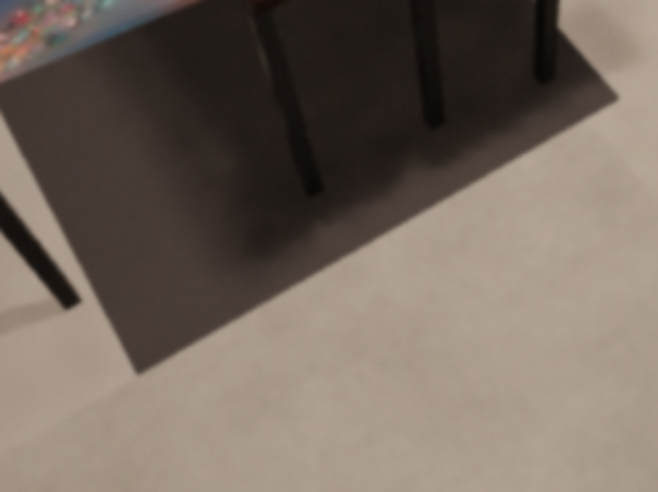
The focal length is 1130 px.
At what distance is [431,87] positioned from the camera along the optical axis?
8.506 ft

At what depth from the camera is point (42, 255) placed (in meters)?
2.457

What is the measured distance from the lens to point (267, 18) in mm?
2131

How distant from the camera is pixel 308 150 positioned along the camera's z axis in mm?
2544

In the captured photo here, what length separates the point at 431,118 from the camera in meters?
2.701

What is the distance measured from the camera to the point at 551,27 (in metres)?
2.570

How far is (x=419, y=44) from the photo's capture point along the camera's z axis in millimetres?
2464

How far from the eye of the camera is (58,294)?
2597mm
